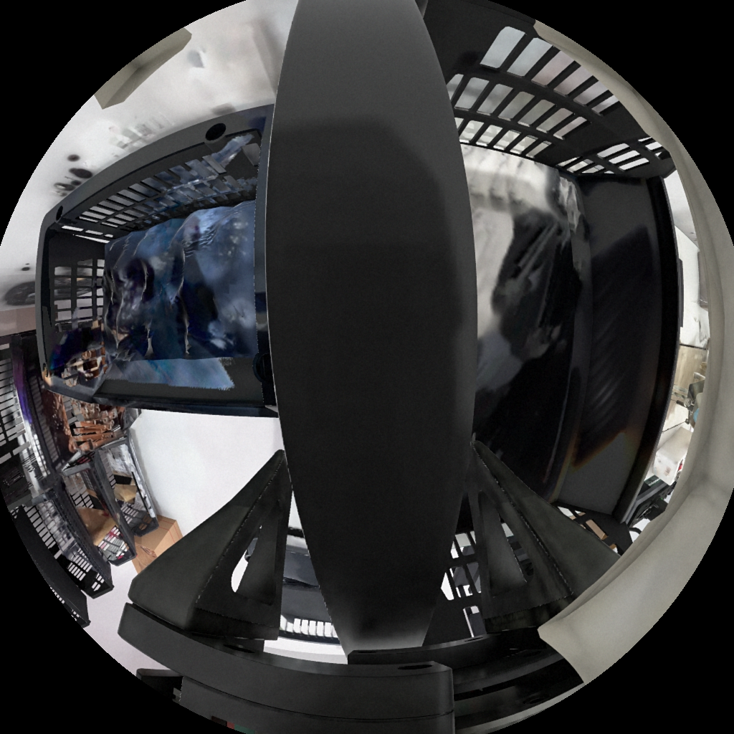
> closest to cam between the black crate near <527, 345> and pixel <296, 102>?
pixel <296, 102>
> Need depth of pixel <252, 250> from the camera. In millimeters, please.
around 302 mm
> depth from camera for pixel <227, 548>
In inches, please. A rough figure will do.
around 2 in
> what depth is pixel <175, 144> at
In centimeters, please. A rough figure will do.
around 15 cm
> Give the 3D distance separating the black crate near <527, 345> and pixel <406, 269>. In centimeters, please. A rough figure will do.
around 23 cm
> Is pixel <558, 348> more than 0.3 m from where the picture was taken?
no
